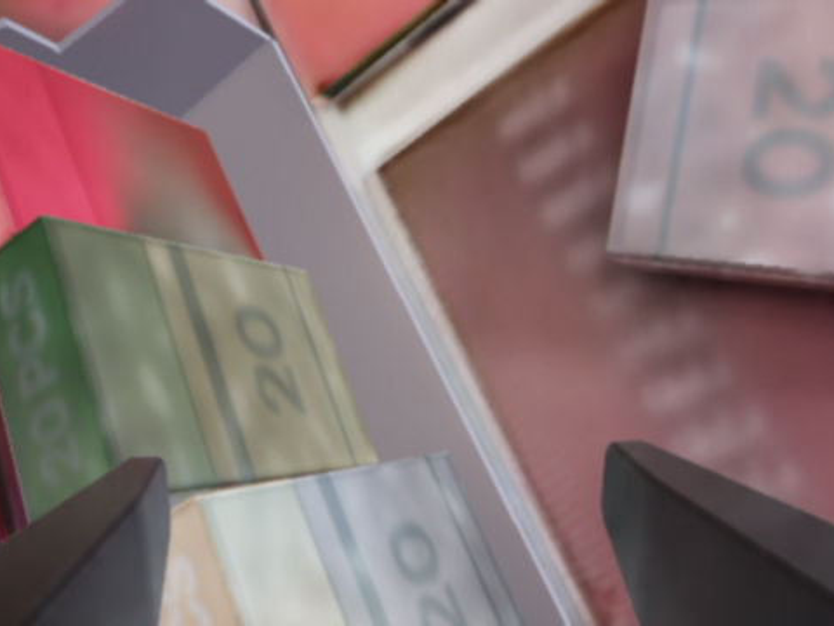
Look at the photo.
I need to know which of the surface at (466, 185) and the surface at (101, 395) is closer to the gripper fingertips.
The surface at (101, 395).
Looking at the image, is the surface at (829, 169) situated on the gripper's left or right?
Right.
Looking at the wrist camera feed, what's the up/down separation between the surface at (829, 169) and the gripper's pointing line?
Up 2.8 cm.
